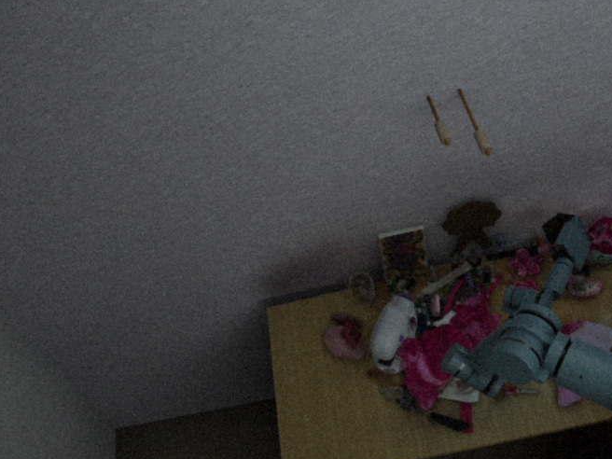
Calculate the distance from the surface at (384, 191) to the surface at (129, 393). No need to be exact.
roughly 1.3 meters

What depth does the camera see the surface at (447, 24) at? No need to be exact.
Depth: 1.6 meters.

depth from camera for the surface at (129, 393)
No need to be exact.
Maybe 2.7 meters.

Check whether the distance from the camera to the surface at (479, 285) exceeds 3.4 meters.
No

